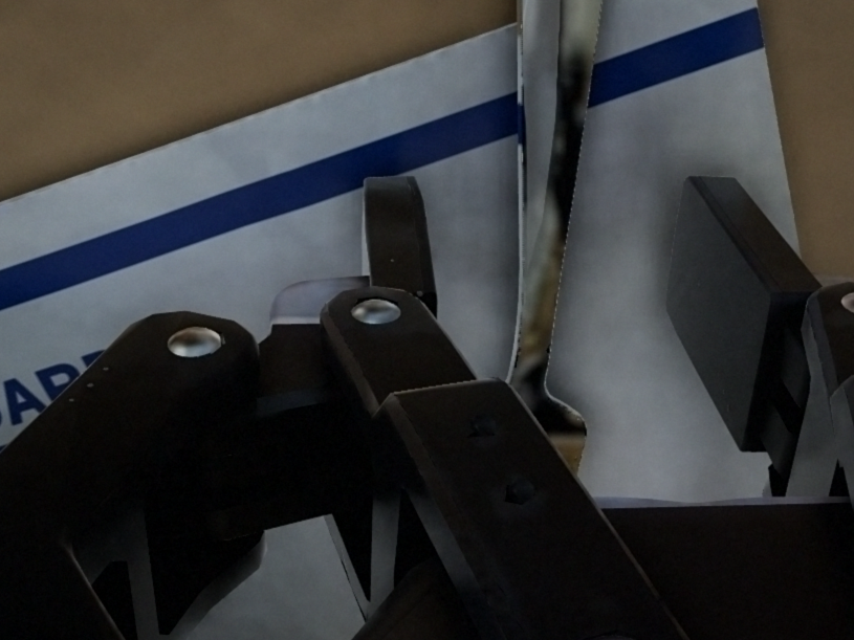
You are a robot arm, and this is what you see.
[request] need to line up on the spot at (692, 30), how much each way
Give it in mm. Say it as you would aloud.
[reply] right: twenty-one millimetres, up: twenty-six millimetres
[request] Up-down offset from the TCP line to the spot at (513, 66), per the wrist camera (mm)? Say it as you would aloud.
[reply] up: twenty-one millimetres
[request] how much further does the gripper need to advance to be level with the spot at (513, 66)
Give it in mm. Say it as you would aloud.
[reply] eleven millimetres
[request] How far off is the spot at (692, 30) from whoever took this picture (mm)? Say it as you would aloud.
[reply] one hundred seventy-one millimetres
[request] The spot at (513, 66) sideways from the fingers: how far (mm)? Say it as you would aloud.
[reply] left: four millimetres
